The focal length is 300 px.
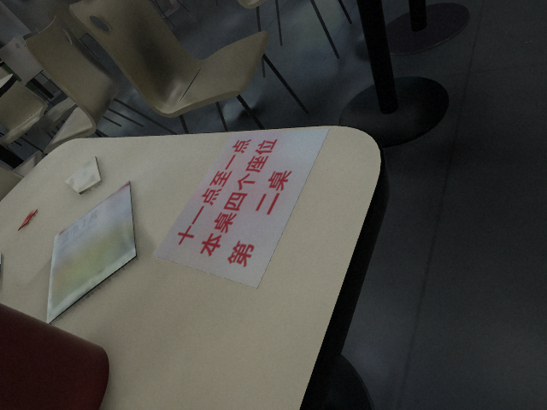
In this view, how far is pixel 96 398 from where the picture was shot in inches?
7.08

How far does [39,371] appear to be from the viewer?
0.507ft

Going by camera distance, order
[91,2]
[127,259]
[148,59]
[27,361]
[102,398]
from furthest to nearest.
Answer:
1. [148,59]
2. [91,2]
3. [127,259]
4. [102,398]
5. [27,361]

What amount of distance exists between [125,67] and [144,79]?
9.7 centimetres

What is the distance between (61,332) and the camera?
0.18 meters

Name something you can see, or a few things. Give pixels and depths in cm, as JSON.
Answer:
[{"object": "chair", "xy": [234, 66], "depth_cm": 121.1}, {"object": "white napkin", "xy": [93, 175], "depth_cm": 37.7}, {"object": "flat rectangular packet", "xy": [112, 237], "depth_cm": 27.3}, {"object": "white paper notice", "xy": [245, 237], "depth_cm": 21.2}]

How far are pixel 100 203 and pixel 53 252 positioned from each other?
6.6 cm

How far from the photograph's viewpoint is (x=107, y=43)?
1100 mm

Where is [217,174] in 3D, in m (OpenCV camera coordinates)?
(-0.051, -0.028, 0.272)

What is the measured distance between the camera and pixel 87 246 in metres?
0.28

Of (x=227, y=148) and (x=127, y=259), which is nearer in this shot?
(x=127, y=259)

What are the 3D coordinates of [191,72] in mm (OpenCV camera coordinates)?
(-392, -638, 1434)

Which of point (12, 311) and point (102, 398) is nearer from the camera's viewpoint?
point (12, 311)

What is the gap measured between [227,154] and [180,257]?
10.8 cm

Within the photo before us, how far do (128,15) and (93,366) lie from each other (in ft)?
4.67

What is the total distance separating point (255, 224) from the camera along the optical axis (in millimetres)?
215

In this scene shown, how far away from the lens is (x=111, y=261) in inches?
10.01

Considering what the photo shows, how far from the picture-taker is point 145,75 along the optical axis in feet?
4.09
